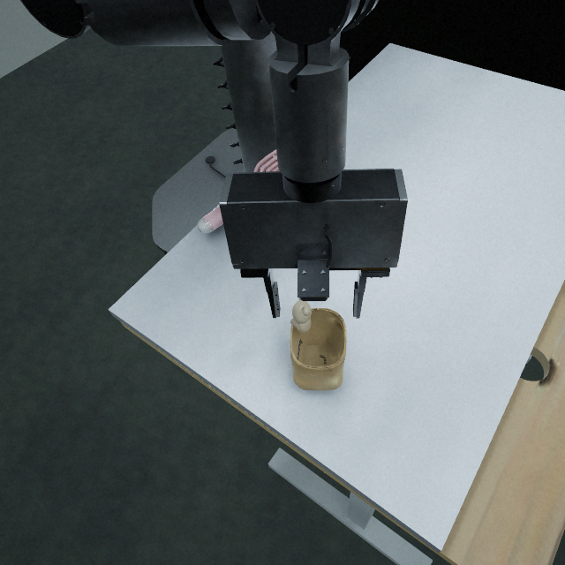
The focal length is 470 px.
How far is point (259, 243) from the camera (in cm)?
39.4
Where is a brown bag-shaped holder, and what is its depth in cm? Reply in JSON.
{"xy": [311, 338], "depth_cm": 57.6}
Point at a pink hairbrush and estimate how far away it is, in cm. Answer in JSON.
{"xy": [216, 220], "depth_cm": 68.9}
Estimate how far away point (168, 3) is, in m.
0.311
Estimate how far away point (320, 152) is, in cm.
32.3
